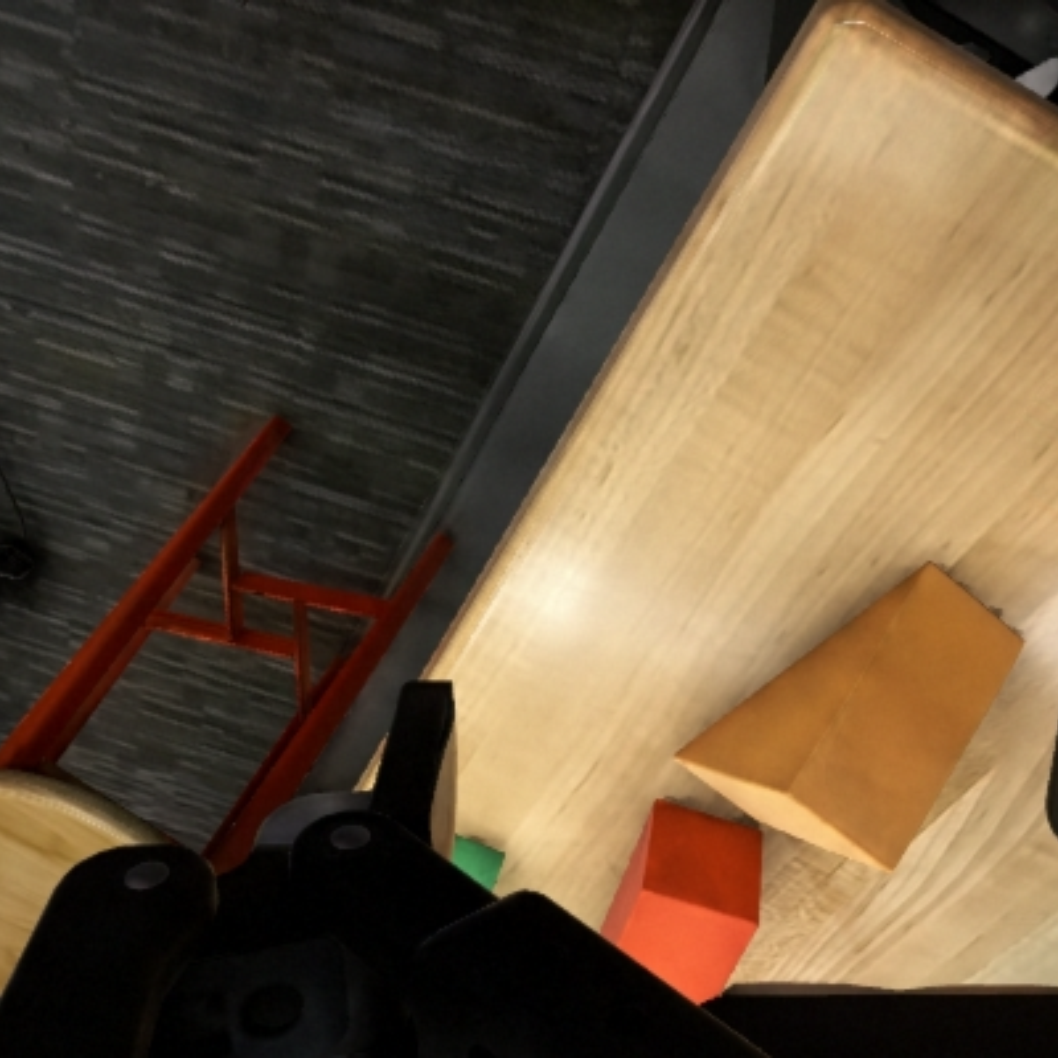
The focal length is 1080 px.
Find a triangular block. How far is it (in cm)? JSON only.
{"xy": [853, 733], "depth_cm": 27.6}
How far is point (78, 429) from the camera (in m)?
1.516
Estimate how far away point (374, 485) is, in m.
1.471
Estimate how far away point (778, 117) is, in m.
0.239
